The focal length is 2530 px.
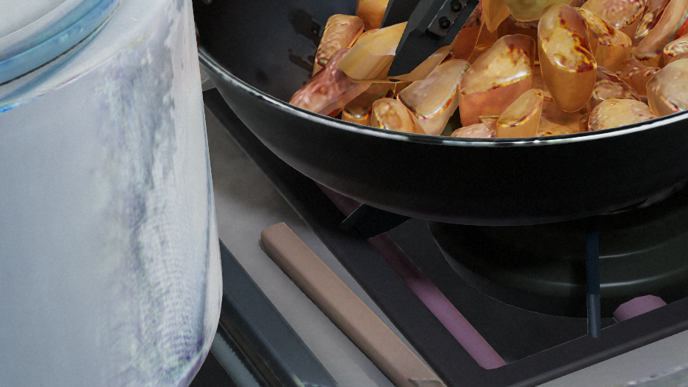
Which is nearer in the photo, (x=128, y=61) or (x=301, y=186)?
(x=128, y=61)

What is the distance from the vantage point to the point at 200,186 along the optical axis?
109.3 cm

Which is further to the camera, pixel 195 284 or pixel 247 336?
pixel 247 336

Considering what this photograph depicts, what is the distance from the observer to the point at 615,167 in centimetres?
114.0

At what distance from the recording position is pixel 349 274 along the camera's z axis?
122.5cm

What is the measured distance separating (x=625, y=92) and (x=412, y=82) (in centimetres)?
11.8

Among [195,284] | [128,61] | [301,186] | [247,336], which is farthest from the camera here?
[301,186]

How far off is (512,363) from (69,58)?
278mm

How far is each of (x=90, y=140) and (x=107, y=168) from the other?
18mm

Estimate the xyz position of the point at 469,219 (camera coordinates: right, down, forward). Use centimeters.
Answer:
(5.8, 1.2, 117.6)

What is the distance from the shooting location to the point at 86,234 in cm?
101.9

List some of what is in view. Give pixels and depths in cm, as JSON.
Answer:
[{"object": "brown wooden handle", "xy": [314, 282], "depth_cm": 120.1}, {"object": "black burner grate", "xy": [322, 212], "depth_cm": 126.3}]

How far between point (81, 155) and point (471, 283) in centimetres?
33.9

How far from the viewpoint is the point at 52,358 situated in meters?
1.036

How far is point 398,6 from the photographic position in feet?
4.037

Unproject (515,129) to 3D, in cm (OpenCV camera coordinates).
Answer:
(8.3, -3.1, 121.8)

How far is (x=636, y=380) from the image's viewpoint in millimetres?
1144

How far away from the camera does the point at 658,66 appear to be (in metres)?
1.292
